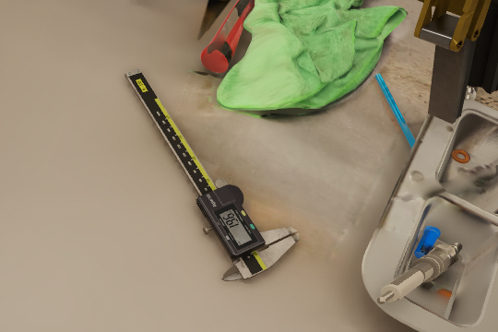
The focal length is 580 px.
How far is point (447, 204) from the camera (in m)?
0.458
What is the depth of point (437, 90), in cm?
42.8
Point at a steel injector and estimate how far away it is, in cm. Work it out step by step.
Pixel: (438, 254)
Edge pixels: (412, 263), (425, 282)
Span in pixels = √((425 - 412)² + (282 - 263)²) = 23 px
Real span ≈ 1.7 cm
Depth = focal length · real span / span in pixels = 580 · 1.7 / 23 = 42.9 cm
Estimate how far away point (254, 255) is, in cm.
44.8
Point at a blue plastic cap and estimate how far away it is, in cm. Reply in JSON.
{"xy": [423, 247], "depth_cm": 45.7}
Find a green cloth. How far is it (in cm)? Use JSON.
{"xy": [344, 45], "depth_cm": 56.5}
